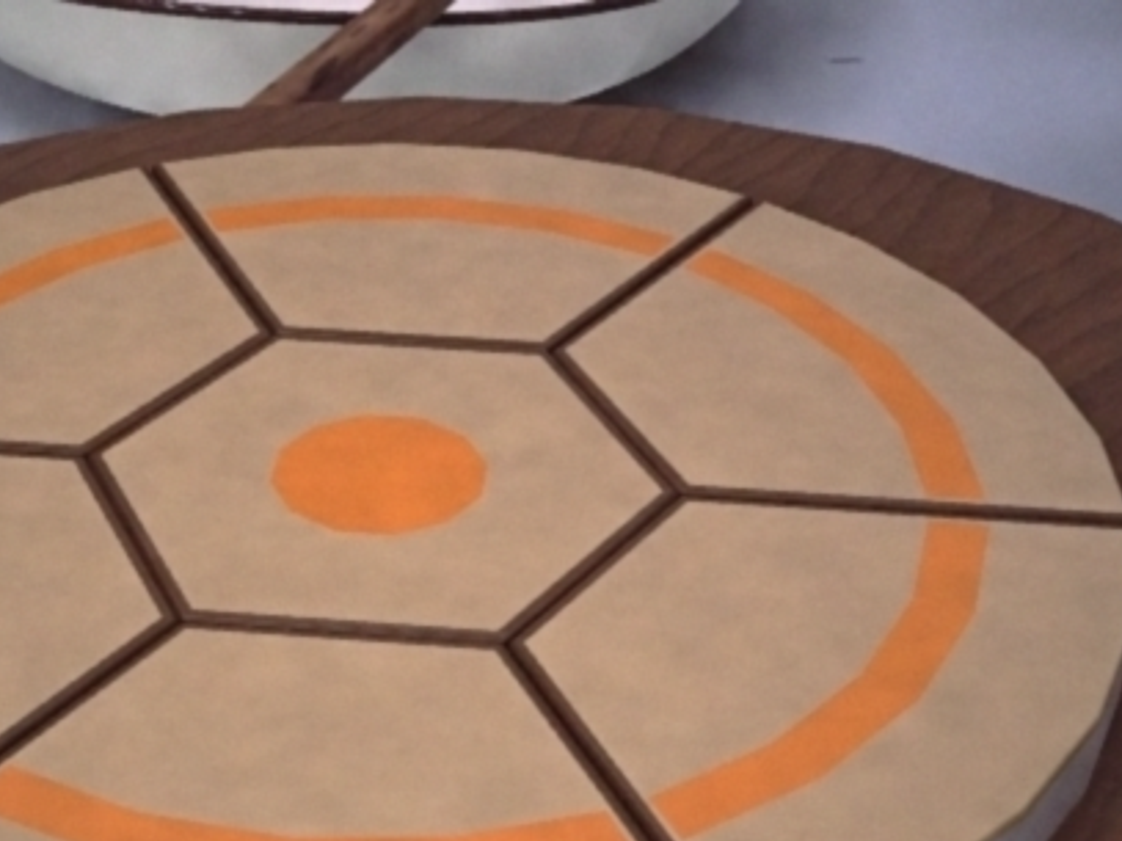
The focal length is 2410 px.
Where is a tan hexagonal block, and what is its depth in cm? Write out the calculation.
Position in the image: (436, 530)
Opposite edges: (94, 473), (664, 511)
Size in pixels = sqrt((664 - 94)^2 + (511 - 473)^2) = 571 px
True size: about 4.8 cm
Depth = focal length * true size / size in pixels = 2410 * 4.8 / 571 = 20.3 cm
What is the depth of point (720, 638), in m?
0.186
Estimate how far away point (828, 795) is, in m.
0.171
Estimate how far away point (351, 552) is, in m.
0.195
